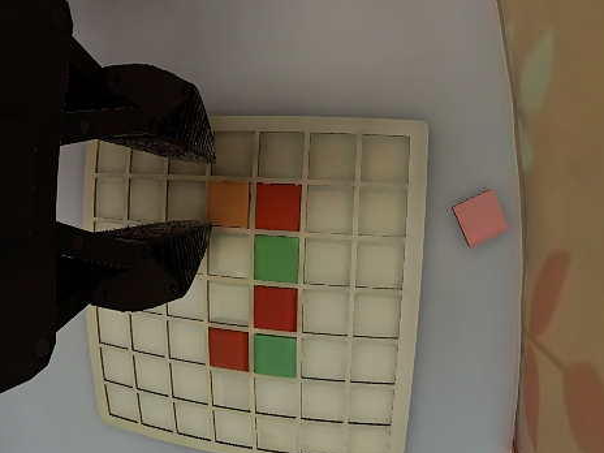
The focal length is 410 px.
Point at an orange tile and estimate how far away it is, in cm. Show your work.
Position in the image: (234, 207)
Edge pixels: (227, 226), (229, 182)
Span in the image = √((229 - 227)² + (226 - 182)²) = 44 px
Actual span ≈ 2.5 cm
Distance from the camera = focal length × actual span / span in the image = 410 × 2.5 / 44 = 23.3 cm
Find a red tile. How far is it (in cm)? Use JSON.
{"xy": [271, 306], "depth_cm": 22.3}
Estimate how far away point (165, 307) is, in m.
0.23
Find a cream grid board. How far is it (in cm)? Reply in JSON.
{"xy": [353, 283], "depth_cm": 22.2}
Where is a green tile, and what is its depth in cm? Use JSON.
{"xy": [284, 349], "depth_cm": 22.3}
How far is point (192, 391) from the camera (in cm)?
23.1
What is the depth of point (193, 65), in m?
0.23
